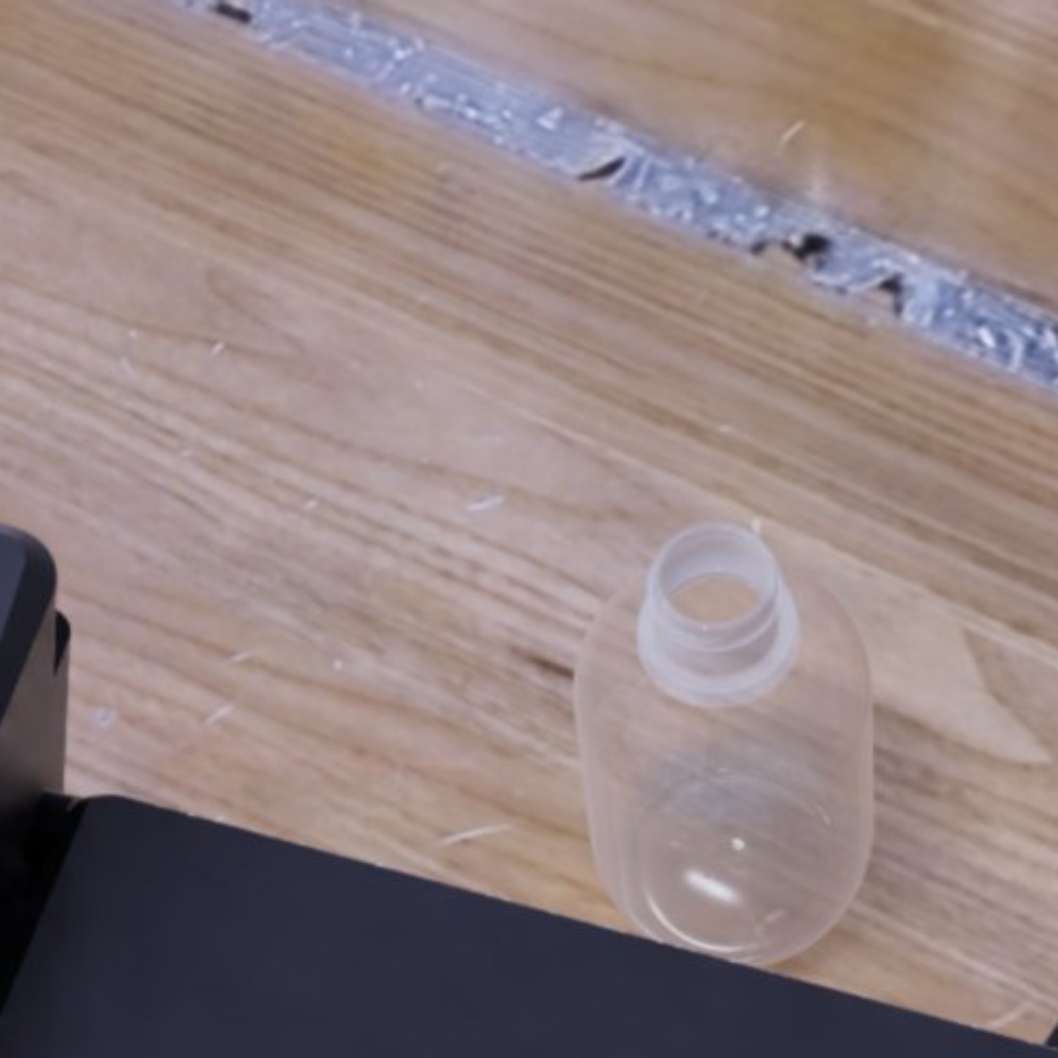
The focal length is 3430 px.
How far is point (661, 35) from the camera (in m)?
0.91
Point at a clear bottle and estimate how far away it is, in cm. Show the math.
Pixel: (676, 806)
Edges: (580, 754), (872, 735)
Apparent size = sqrt((872 - 580)^2 + (754 - 735)^2) = 293 px
Actual size ≈ 6.1 cm
Depth = focal length * actual size / apparent size = 3430 * 6.1 / 293 = 71.4 cm
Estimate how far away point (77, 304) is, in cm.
87.1
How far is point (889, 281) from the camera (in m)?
0.87
